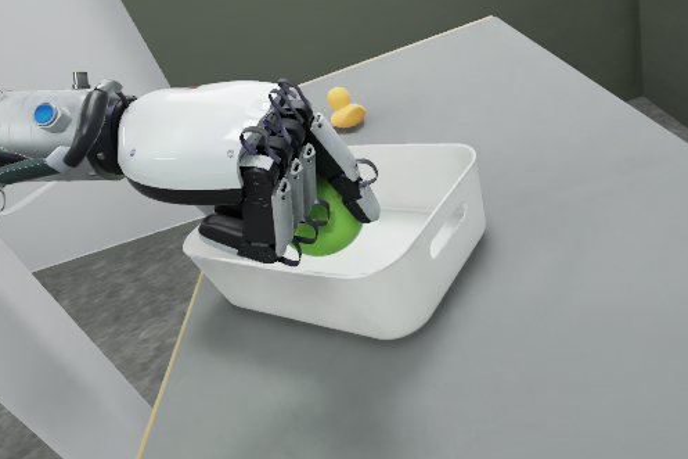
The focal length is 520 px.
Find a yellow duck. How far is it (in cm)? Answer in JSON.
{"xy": [344, 111], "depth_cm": 92.8}
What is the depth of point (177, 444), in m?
0.453
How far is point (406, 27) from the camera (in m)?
2.083
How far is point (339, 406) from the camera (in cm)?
43.4
